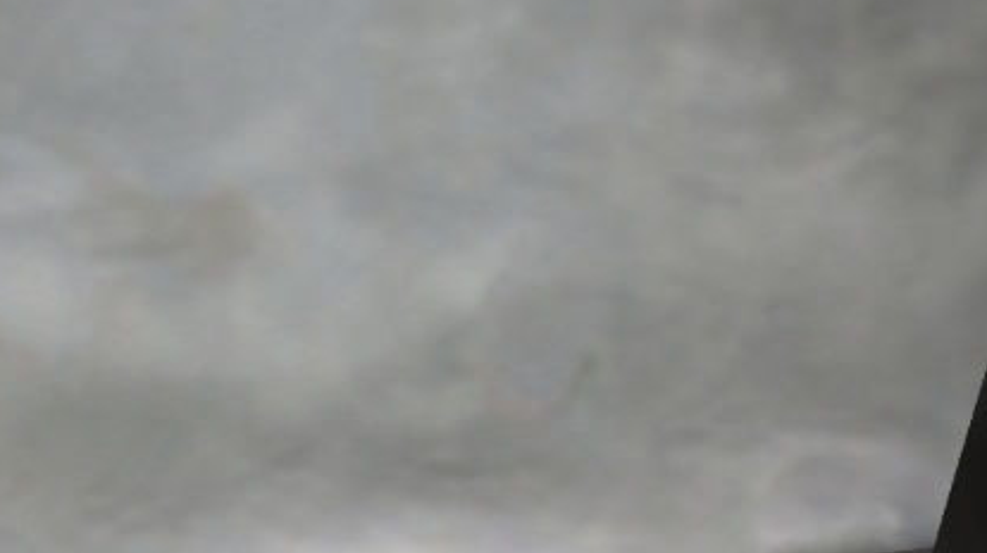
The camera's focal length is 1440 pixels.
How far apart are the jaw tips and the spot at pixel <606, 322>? 16.7 cm.
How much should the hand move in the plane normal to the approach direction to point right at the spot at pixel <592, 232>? 5.3 cm to the right and 7.3 cm down.
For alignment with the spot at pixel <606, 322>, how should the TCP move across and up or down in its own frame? 5.7 cm to the right and 9.0 cm down.
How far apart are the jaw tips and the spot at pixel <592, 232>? 15.9 cm.
